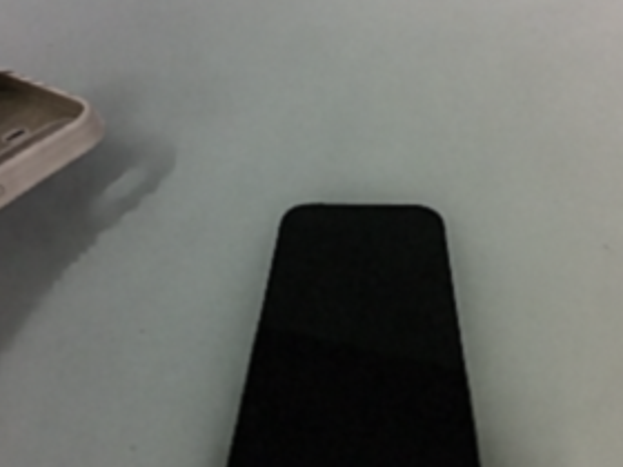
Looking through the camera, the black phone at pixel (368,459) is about 0.104 m away.
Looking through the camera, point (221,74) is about 0.281 m away.
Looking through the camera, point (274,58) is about 0.288 m away.
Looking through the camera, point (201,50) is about 0.301 m away.
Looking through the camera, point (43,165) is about 0.166 m away.
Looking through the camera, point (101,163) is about 0.238 m away.
